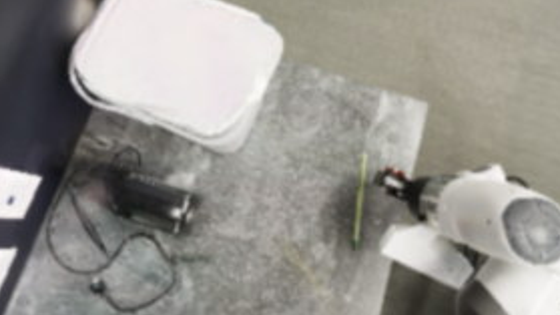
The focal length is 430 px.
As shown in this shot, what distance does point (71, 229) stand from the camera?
780mm

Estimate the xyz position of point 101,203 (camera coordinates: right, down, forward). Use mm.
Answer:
(-325, 81, 789)

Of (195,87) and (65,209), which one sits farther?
(65,209)

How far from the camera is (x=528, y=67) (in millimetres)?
1789

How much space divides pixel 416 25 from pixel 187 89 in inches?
59.48

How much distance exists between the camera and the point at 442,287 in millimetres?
1635

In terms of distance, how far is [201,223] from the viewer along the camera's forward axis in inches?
31.09

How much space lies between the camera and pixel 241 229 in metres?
0.79

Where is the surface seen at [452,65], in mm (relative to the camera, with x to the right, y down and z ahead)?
(734, -396, 1778)

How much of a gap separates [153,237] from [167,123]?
0.29 meters

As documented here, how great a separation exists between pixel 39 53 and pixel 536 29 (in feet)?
6.41

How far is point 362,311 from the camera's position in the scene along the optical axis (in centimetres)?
77.6

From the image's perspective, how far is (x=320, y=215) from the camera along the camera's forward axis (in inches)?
31.47

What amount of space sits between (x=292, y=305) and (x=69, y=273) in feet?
1.29

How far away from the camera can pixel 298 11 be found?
179.3 centimetres

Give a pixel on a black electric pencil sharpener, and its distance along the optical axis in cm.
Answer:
(157, 203), 69.0 cm

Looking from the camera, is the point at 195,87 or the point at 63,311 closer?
the point at 195,87

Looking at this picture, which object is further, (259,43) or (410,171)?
(410,171)
